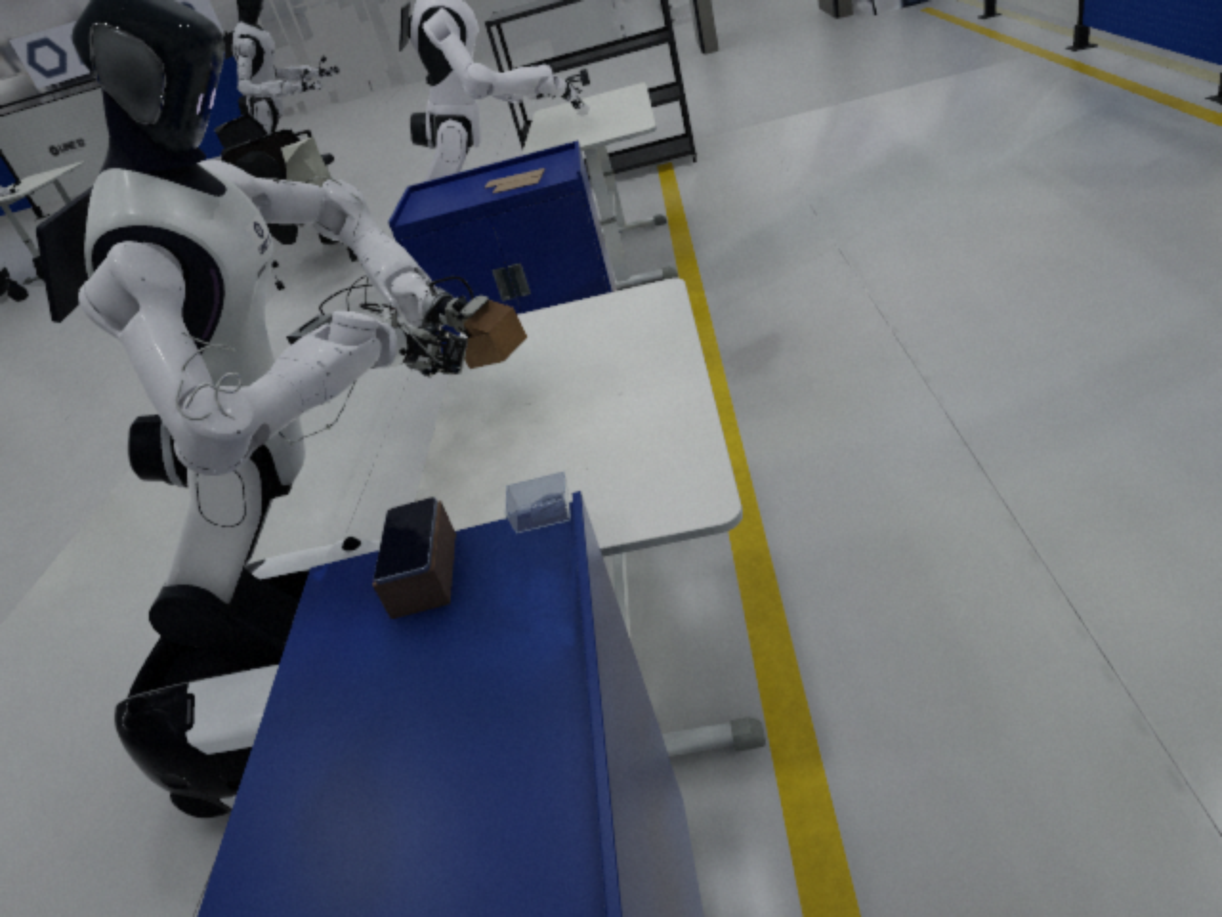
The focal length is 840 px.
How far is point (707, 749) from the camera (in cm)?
180.4
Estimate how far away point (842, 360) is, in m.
3.00
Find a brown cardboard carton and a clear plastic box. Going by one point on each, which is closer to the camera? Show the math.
Brown cardboard carton: pixel (485, 329), depth: about 167.1 cm
Clear plastic box: pixel (533, 518), depth: about 117.4 cm
Compare the depths: 117.4 < 167.1
Closer: clear plastic box
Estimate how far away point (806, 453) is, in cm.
259.9
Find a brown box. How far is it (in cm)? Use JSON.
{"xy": [421, 589], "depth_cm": 107.9}
